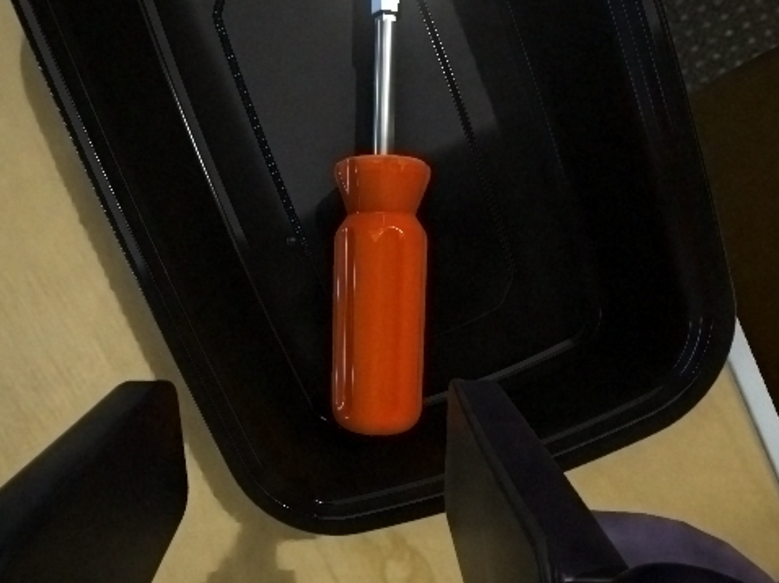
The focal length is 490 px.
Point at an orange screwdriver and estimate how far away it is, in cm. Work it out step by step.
Pixel: (383, 220)
Edges: (339, 187), (426, 188)
Size in the image = sqrt((426 - 339)^2 + (188 - 187)^2) = 87 px
Real size: about 2.7 cm
Distance = focal length * real size / size in the image = 490 * 2.7 / 87 = 15.2 cm
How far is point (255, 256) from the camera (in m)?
0.18
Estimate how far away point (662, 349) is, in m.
0.14
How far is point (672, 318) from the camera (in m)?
0.14
